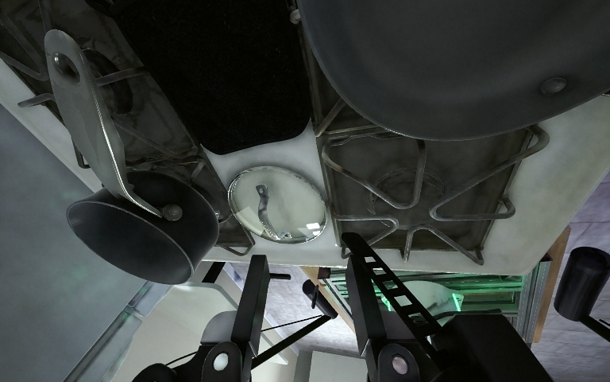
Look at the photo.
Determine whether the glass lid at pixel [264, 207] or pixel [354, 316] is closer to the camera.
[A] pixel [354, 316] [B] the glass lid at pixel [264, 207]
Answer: A
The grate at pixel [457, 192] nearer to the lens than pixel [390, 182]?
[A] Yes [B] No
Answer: A
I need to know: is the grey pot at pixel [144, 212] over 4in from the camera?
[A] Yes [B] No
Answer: A
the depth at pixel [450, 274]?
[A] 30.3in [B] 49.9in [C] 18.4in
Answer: C
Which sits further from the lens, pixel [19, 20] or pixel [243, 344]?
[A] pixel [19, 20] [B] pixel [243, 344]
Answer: A
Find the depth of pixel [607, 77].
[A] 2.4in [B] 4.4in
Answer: B
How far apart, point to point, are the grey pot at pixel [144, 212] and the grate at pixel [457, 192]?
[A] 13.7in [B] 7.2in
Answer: A
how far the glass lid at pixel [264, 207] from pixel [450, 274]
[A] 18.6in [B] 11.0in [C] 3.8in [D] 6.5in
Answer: A
